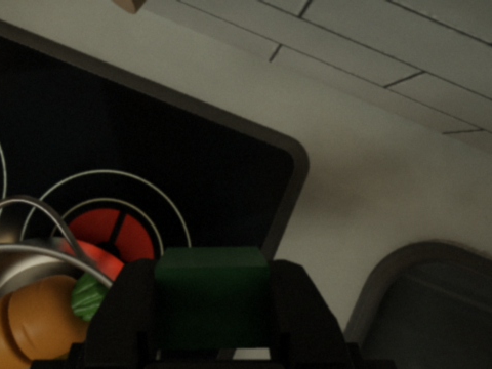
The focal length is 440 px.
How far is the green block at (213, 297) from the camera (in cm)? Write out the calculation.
True span ≈ 3.6 cm
Edges: (156, 298), (269, 297)
Span in the image = sqrt((269 - 156)^2 + (298 - 297)^2) = 113 px
Distance = focal length * true span / span in the image = 440 * 3.6 / 113 = 14.0 cm
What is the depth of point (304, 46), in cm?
18.5
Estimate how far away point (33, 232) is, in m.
0.232
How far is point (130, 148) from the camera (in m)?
0.230
